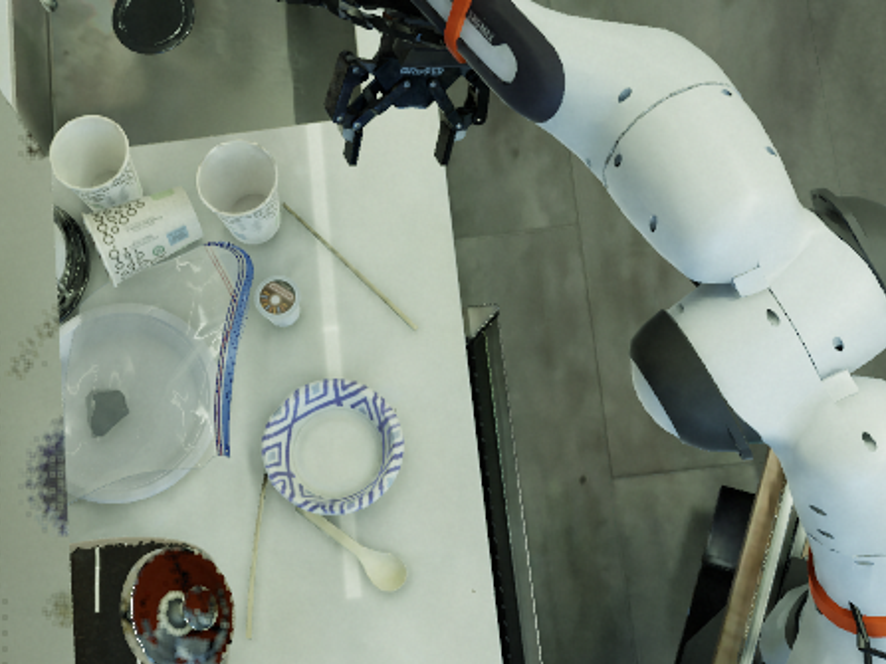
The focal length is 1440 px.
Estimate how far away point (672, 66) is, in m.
0.97
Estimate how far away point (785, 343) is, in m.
0.97
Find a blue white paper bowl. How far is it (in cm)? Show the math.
Pixel: (349, 460)
Edges: (283, 496), (382, 397)
Apparent span = sqrt((382 - 283)^2 + (496 - 397)^2) = 140 px
True span: about 15.0 cm
Depth = focal length * true span / apparent span = 1440 * 15.0 / 140 = 154.3 cm
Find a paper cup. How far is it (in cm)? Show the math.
Pixel: (238, 171)
Edges: (237, 141), (237, 237)
Apparent span = 237 - 141 = 96 px
True span: about 10.9 cm
Depth = focal length * true span / apparent span = 1440 * 10.9 / 96 = 163.5 cm
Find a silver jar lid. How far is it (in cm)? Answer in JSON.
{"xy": [179, 611], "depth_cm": 138.4}
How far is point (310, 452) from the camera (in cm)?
157.8
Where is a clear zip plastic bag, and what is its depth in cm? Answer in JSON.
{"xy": [193, 330], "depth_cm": 152.4}
